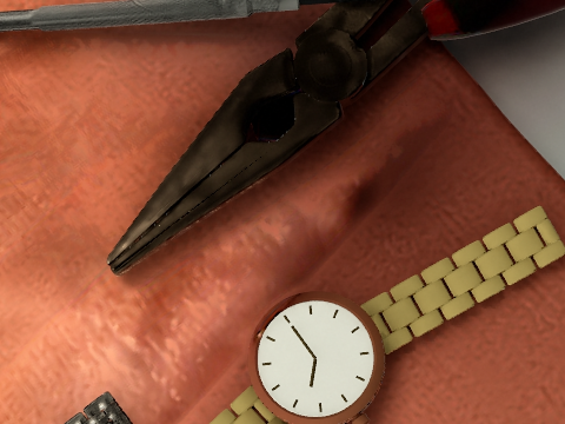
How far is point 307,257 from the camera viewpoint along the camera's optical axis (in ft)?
2.00

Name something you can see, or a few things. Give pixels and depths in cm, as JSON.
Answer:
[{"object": "gold watch", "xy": [317, 333], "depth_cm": 60.1}, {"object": "long nose pliers", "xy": [298, 91], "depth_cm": 61.2}]

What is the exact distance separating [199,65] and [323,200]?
38 mm

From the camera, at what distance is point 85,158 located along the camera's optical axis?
0.62 metres

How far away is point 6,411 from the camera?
61.2cm

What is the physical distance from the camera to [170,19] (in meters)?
0.61

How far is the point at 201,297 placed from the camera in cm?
61.2

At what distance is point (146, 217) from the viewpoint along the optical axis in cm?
60.8

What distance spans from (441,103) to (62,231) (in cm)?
8.1

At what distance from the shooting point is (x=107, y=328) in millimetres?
613

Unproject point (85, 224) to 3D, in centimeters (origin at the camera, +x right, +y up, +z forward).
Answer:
(-4.0, -0.2, 61.6)

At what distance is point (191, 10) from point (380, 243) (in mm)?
60

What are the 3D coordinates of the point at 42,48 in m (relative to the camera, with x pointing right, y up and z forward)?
(-0.049, 0.033, 0.622)

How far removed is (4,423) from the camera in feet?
2.01

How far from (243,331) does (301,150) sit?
0.04 metres
